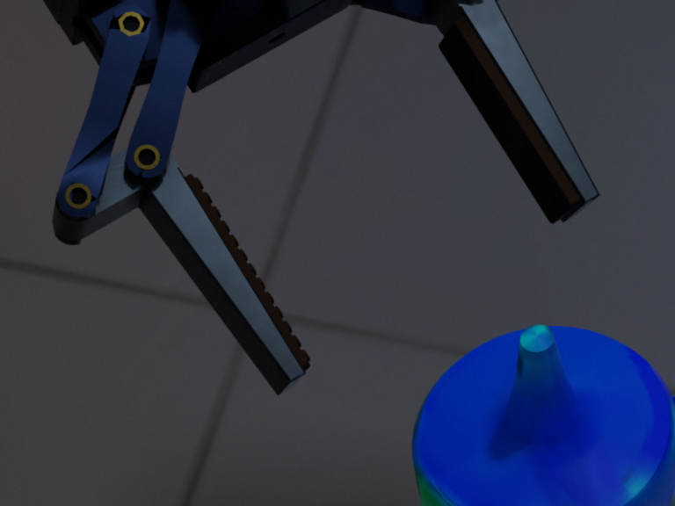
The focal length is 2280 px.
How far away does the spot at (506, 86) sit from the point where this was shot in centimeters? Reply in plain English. The camera is 55.0 cm from the spot at (506, 86).
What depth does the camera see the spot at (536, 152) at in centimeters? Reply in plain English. About 54.8 cm from the camera.
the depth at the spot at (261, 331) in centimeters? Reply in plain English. Its depth is about 52.8 cm.
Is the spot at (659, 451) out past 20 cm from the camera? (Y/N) Y.
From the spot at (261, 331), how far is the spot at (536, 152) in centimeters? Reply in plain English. ~8.1 cm
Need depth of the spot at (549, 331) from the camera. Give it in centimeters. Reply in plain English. The depth is 49.4 cm.
